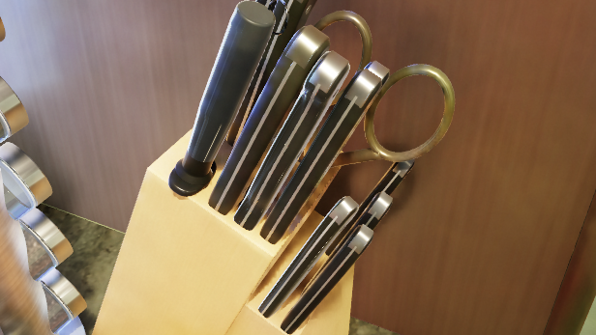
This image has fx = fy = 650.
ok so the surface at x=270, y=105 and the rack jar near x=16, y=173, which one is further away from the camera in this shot rack jar near x=16, y=173
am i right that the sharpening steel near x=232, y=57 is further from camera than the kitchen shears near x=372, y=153 nope
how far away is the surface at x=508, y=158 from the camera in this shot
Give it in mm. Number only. 417
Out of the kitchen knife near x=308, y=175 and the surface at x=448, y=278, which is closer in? kitchen knife near x=308, y=175
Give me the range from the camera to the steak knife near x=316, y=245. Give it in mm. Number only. 350
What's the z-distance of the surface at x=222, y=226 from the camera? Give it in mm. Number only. 370
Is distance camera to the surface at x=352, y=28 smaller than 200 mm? nope
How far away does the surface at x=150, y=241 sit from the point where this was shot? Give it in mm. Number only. 410
